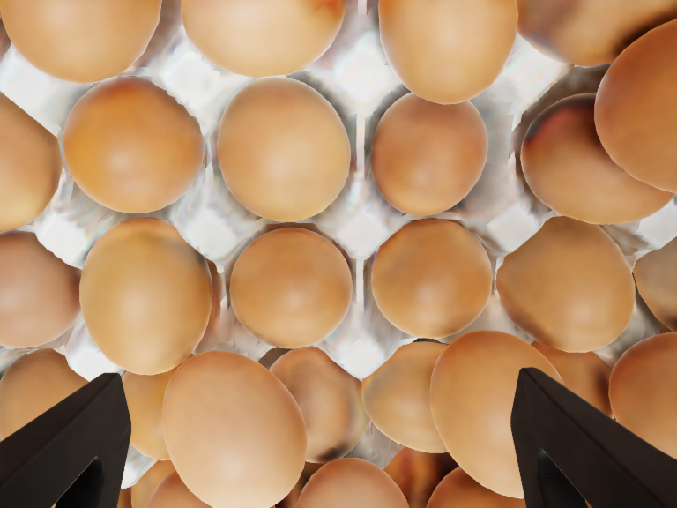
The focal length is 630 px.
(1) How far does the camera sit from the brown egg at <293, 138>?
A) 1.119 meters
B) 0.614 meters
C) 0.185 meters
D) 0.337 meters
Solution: C
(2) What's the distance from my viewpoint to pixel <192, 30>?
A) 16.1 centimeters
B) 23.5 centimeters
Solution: A
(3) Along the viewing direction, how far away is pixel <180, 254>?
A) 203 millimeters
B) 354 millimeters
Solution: A
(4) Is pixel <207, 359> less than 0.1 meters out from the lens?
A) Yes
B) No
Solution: B
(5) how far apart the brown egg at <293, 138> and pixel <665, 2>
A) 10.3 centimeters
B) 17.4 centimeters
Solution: A
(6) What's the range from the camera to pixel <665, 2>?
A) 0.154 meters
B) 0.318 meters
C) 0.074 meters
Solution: A
